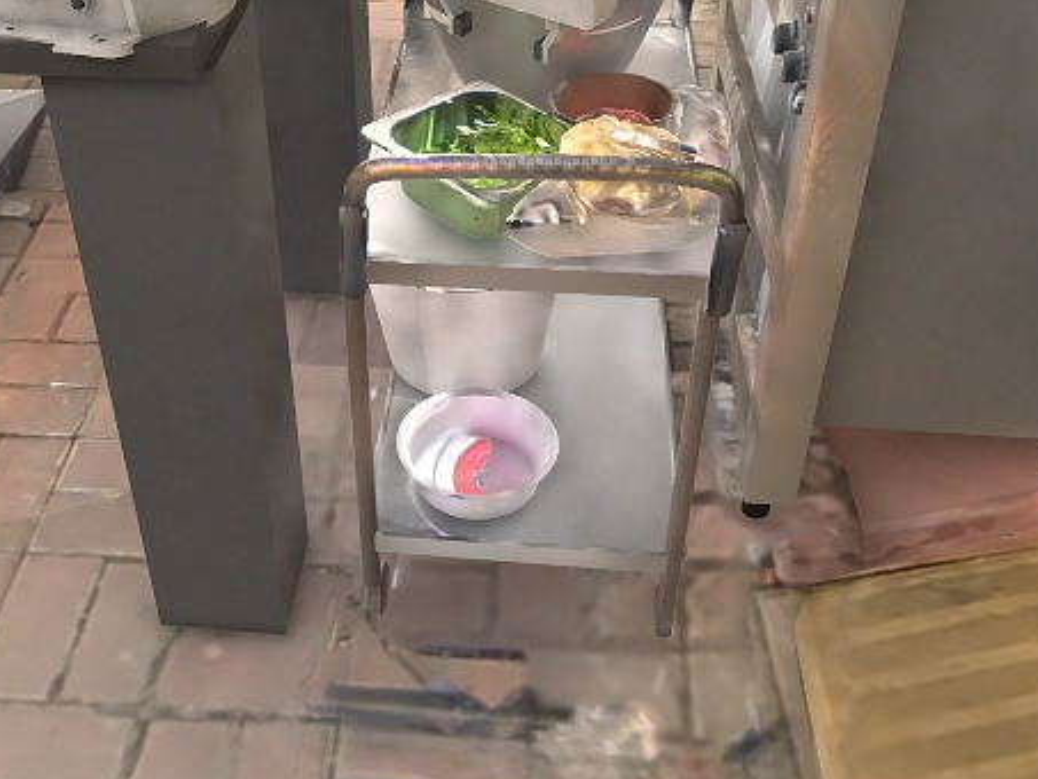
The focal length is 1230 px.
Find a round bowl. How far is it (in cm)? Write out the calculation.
Location: (498, 450)
Edge pixels: (428, 398), (529, 499)
Size in the image = √((529 − 428)² + (499 − 398)²) = 143 px
True size ≈ 16.1 cm
Distance from the camera = focal length × true size / size in the image = 1230 × 16.1 / 143 = 138.5 cm
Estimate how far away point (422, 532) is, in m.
1.271
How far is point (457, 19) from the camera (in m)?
1.080
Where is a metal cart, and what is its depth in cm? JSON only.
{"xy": [603, 470], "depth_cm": 133.3}
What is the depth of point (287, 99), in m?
1.644
